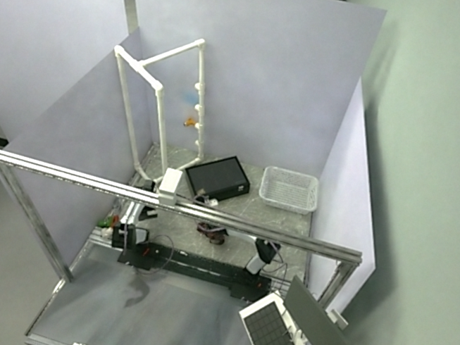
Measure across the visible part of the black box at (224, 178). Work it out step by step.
True size ≈ 36.3 cm
Opposite edges: (188, 187), (245, 174)
Size in pixels = √((245 − 188)² + (187 − 174)²) = 58 px
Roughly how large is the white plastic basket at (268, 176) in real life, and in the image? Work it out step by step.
True size ≈ 35.2 cm
Opposite edges: (261, 183), (317, 197)
Size in pixels = √((317 − 261)² + (197 − 183)²) = 58 px
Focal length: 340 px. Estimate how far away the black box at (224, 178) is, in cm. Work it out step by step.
Distance = focal length × true size / size in pixels = 340 × 36.3 / 58 = 212.8 cm
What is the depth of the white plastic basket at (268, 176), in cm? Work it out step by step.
Distance = focal length × true size / size in pixels = 340 × 35.2 / 58 = 206.3 cm
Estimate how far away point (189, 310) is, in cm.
165.3
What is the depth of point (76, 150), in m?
1.56
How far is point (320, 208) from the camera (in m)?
2.02
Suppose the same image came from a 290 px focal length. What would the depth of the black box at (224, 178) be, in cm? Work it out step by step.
Distance = focal length × true size / size in pixels = 290 × 36.3 / 58 = 181.5 cm
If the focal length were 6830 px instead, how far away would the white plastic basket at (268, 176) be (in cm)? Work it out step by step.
Distance = focal length × true size / size in pixels = 6830 × 35.2 / 58 = 4145.1 cm
